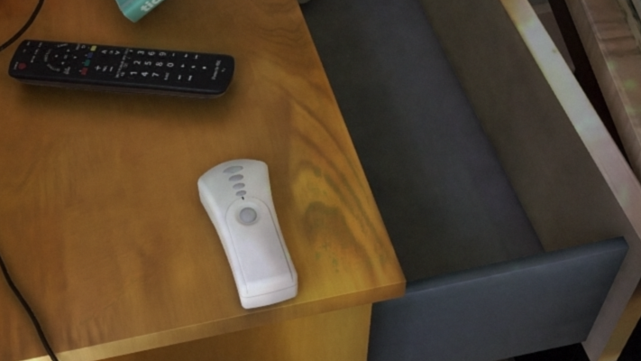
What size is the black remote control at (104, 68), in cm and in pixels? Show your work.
Actual size: about 21.4 cm
Edges: (10, 61), (233, 78)
Apparent size = sqrt((233 - 10)^2 + (78 - 61)^2) = 224 px
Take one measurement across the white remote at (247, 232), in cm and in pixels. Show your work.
Actual size: about 4.9 cm
Edges: (221, 240), (278, 224)
Apparent size = sqrt((278 - 221)^2 + (240 - 224)^2) = 59 px
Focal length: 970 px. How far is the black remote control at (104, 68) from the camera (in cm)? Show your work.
Distance from the camera = focal length * actual size / apparent size = 970 * 21.4 / 224 = 92.7 cm
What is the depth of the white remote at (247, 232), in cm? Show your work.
Distance from the camera = focal length * actual size / apparent size = 970 * 4.9 / 59 = 80.6 cm
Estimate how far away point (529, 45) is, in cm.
98.2
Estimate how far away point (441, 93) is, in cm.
119.3
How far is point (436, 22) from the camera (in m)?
1.243
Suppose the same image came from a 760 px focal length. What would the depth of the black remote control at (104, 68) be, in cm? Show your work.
Distance from the camera = focal length * actual size / apparent size = 760 * 21.4 / 224 = 72.6 cm
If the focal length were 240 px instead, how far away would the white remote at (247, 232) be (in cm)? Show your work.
Distance from the camera = focal length * actual size / apparent size = 240 * 4.9 / 59 = 19.9 cm
